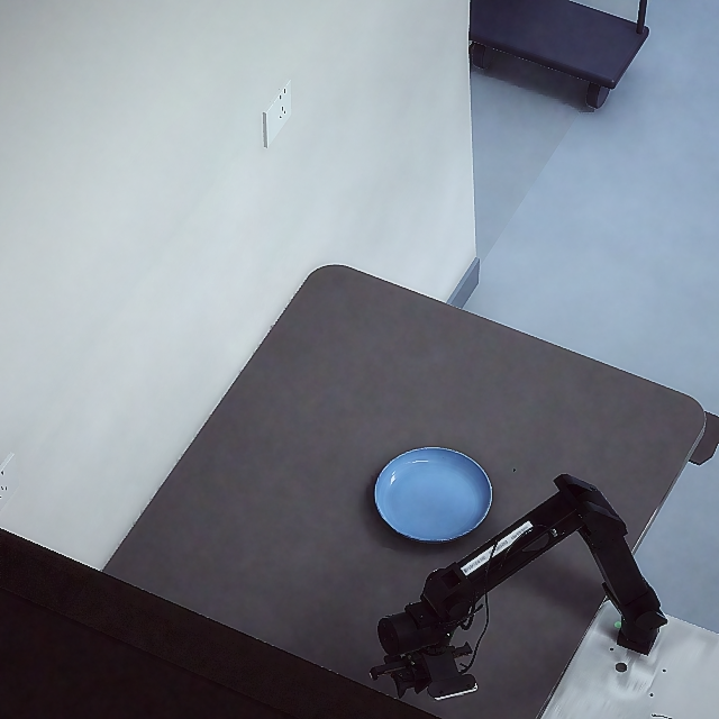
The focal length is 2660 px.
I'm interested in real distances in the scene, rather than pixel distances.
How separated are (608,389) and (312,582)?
0.656 meters

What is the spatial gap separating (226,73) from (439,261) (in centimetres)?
145.5

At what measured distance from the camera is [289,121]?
14.656 feet

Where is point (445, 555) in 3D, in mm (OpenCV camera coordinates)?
(143, 326, 4420)

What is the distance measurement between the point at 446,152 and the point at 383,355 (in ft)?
2.475

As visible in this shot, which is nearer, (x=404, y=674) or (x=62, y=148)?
(x=62, y=148)

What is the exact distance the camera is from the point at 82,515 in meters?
4.251

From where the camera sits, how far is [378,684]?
425.8 cm

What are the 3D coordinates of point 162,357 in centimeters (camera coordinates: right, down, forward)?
(-32.1, -0.3, 432.3)

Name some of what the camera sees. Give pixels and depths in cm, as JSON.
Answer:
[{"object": "blue plate", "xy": [449, 487], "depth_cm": 450.5}]

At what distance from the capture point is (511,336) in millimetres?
4726

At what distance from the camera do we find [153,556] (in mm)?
4421

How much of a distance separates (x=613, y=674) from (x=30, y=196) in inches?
50.42

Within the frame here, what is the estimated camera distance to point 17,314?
375.7 cm

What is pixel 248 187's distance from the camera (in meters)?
4.404

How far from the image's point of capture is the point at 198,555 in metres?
4.422

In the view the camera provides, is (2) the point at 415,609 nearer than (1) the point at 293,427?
Yes

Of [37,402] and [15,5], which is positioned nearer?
[15,5]
